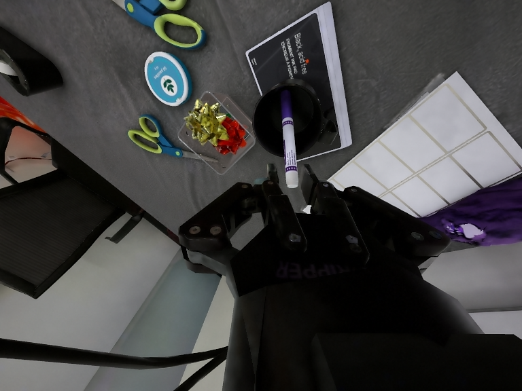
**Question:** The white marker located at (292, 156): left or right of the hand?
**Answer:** Right

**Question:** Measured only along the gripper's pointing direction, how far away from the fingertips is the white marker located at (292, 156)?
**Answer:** 1.9 inches

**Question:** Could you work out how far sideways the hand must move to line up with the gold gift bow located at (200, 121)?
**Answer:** 4.4 inches to the left

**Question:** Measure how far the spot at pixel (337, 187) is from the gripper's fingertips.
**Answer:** 9.5 inches

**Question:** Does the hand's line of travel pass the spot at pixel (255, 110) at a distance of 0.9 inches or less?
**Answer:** No

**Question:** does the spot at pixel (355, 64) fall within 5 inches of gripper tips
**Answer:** No

